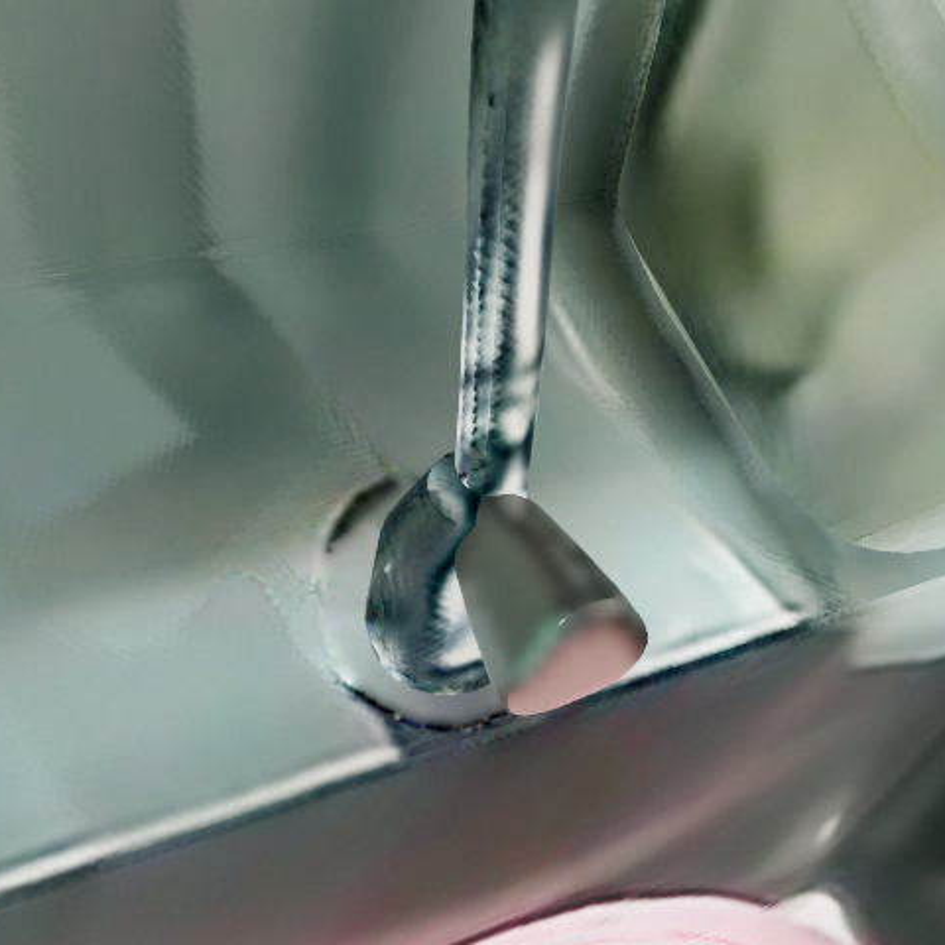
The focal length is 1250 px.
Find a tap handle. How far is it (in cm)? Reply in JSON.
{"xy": [542, 627], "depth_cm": 22.8}
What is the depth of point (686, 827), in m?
0.423
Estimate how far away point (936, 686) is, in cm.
42.5
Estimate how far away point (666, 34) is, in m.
0.326
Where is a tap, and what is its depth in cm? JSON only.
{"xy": [434, 617], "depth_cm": 26.0}
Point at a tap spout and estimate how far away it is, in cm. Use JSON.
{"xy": [506, 262], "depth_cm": 21.4}
